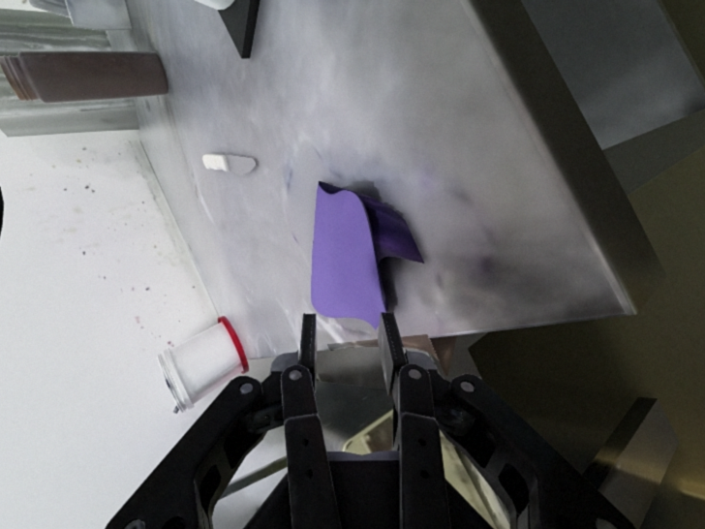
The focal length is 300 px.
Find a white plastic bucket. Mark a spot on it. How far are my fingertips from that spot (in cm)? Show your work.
Where the fingertips would meet: pixel (348, 326), depth ≈ 16.3 cm
White plastic bucket: pixel (194, 380), depth ≈ 77.0 cm
Ahead = object depth − fingertip depth = 77.0 − 16.3 = 60.7 cm
Right of the fingertips ≈ -35.5 cm
Down from the fingertips ≈ 23.5 cm
Distance = √(ahead² + right² + down²) = √(60.7² + (-35.5)² + 23.5²) = 74.1 cm
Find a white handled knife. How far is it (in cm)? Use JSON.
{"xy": [218, 164], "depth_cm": 37.4}
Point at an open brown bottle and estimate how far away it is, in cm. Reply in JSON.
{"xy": [65, 79], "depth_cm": 40.3}
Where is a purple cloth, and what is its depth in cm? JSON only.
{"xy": [365, 227], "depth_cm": 17.5}
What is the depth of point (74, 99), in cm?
42.6
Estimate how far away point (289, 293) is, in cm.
36.5
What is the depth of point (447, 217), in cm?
14.5
